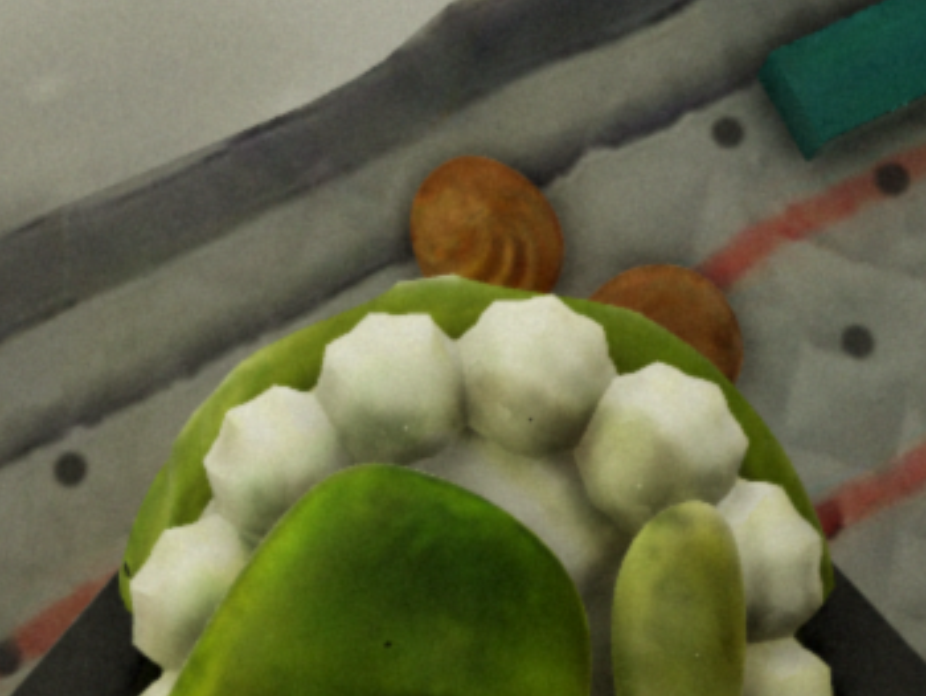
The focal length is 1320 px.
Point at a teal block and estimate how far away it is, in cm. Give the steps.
Location: (826, 78)
Opposite edges: (862, 10), (911, 113)
Apparent size = sqrt((911 - 862)^2 + (113 - 10)^2) = 114 px
Physical size: about 3.1 cm
Depth = focal length * physical size / apparent size = 1320 * 3.1 / 114 = 35.9 cm
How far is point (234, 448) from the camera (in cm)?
10.6
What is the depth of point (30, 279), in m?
0.343
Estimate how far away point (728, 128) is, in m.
0.356
